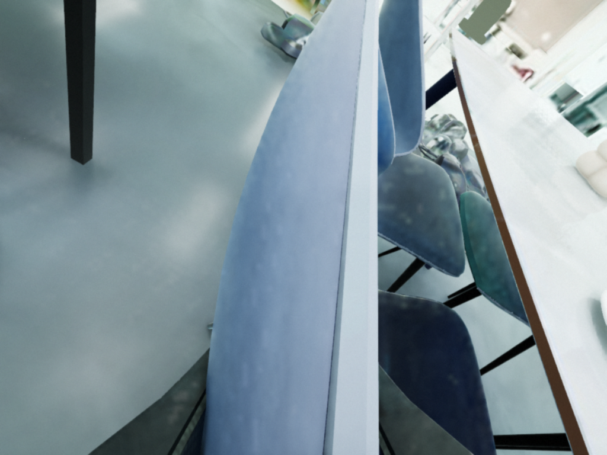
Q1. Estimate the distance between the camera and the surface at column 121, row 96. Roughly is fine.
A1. Around 111 centimetres.

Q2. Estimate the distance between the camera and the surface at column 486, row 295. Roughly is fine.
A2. Around 77 centimetres.

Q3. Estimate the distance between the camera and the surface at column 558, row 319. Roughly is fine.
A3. Around 24 centimetres.

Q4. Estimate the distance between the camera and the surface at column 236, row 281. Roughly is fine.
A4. Around 6 centimetres.

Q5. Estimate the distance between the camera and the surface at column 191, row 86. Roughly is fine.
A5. Around 133 centimetres.

